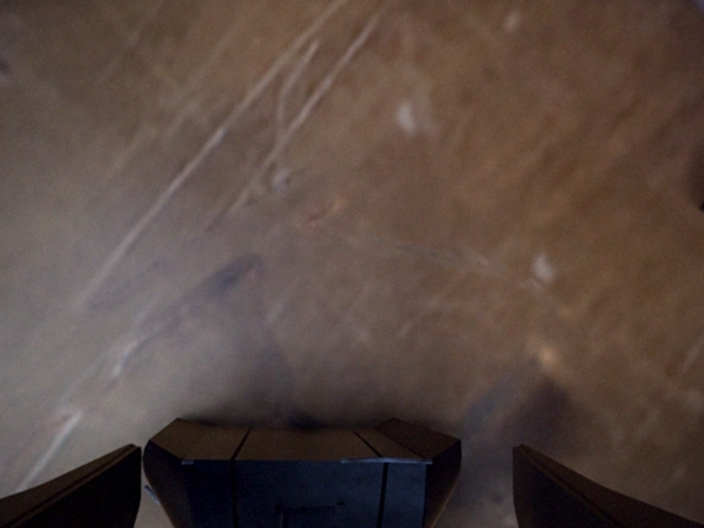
range to the spot at (474, 437) from gripper tips = 48 mm
nearer jaws the spot at (374, 407) vs the spot at (412, 200) = the spot at (374, 407)
